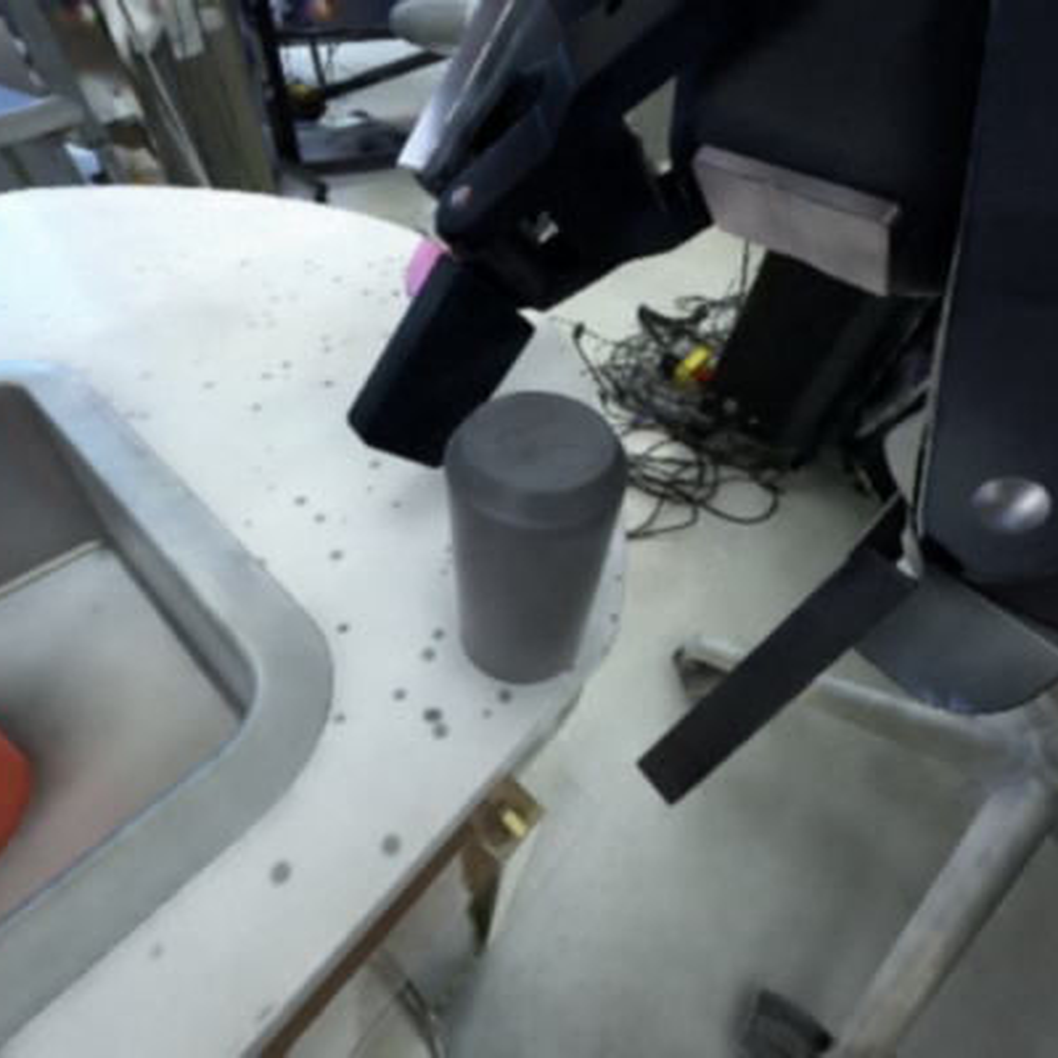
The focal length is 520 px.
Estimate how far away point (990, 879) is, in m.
0.437
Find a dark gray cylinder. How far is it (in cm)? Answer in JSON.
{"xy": [519, 559], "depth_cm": 7.4}
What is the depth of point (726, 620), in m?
0.778
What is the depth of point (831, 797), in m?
0.622
